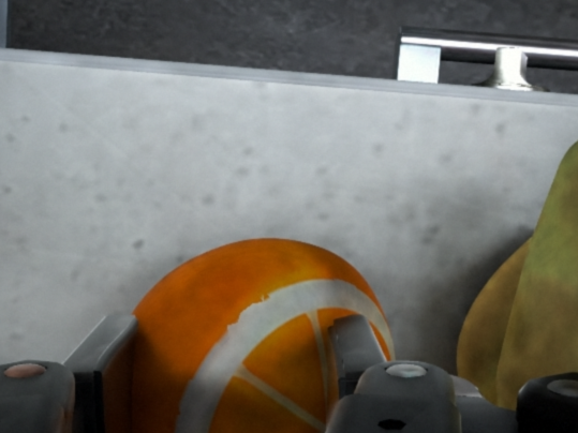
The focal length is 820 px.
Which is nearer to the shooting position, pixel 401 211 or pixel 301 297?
pixel 301 297

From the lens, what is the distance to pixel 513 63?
1.215ft

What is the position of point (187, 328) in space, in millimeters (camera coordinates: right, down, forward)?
(-16, 18, 130)

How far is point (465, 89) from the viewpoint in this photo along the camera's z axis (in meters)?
0.187

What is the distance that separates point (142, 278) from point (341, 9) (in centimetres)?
91.0

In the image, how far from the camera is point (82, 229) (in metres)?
0.186

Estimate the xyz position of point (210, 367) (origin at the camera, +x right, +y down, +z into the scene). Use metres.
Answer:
(-0.012, 0.024, 0.128)

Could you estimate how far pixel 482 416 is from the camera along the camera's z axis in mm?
101

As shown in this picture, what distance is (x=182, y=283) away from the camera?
13.7 centimetres

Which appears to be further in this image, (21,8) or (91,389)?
(21,8)

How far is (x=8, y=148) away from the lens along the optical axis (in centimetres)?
18.3

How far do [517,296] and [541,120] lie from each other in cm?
5.5

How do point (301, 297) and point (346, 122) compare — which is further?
point (346, 122)

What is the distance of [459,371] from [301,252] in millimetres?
51

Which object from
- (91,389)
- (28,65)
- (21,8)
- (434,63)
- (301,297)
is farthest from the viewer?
(21,8)

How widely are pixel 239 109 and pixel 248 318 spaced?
6.7 cm

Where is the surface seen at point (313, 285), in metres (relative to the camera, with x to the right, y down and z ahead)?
(0.004, 0.012, 0.139)

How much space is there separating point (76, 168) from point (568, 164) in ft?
0.344

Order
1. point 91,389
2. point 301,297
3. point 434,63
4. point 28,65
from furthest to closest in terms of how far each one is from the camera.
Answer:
point 434,63, point 28,65, point 301,297, point 91,389

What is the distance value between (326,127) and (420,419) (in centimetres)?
12.0

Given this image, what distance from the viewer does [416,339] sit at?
0.192 meters

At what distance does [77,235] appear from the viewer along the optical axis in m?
0.186

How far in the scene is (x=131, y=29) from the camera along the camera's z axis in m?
1.038
